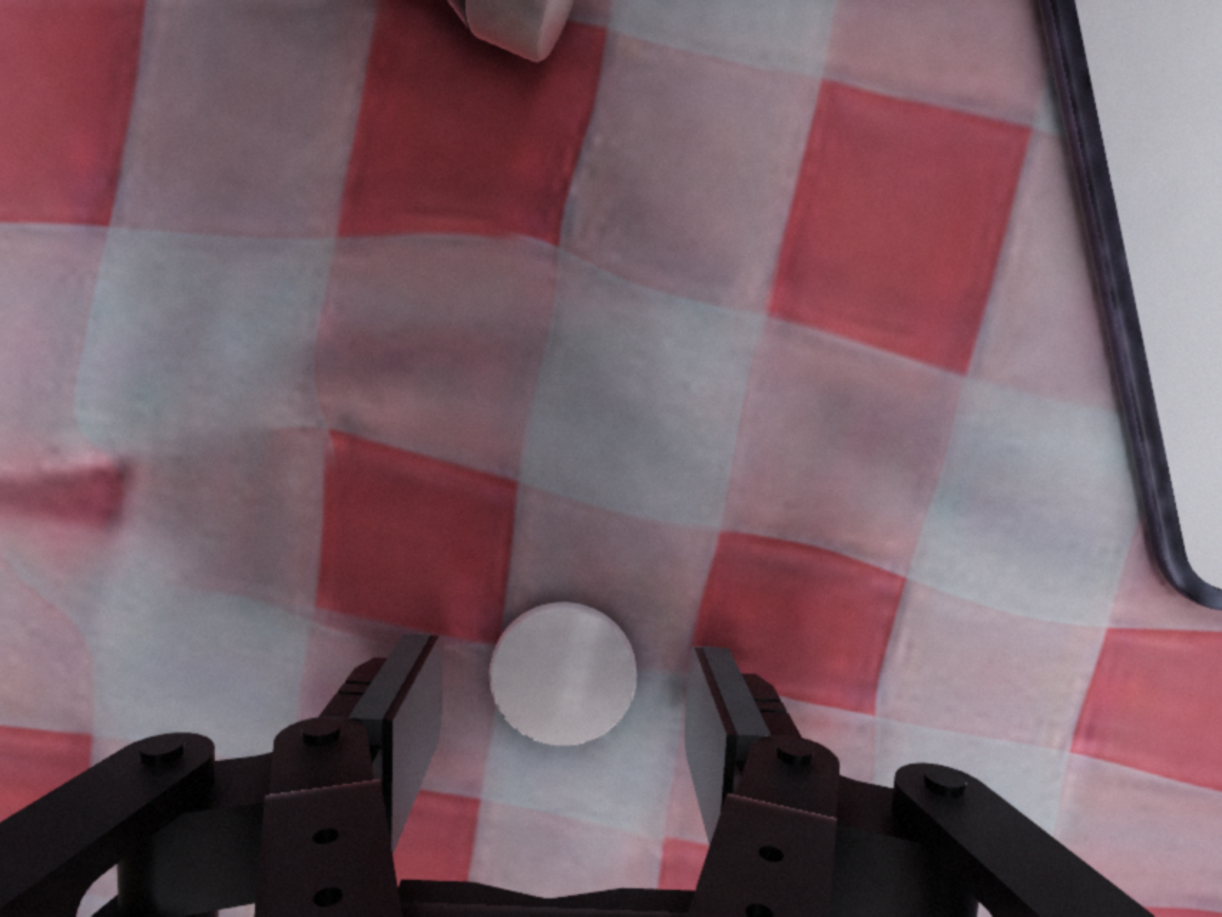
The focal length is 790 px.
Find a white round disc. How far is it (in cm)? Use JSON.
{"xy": [588, 692], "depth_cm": 15.7}
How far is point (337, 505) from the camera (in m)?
0.159
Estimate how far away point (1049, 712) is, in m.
0.167
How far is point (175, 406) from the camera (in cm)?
15.6
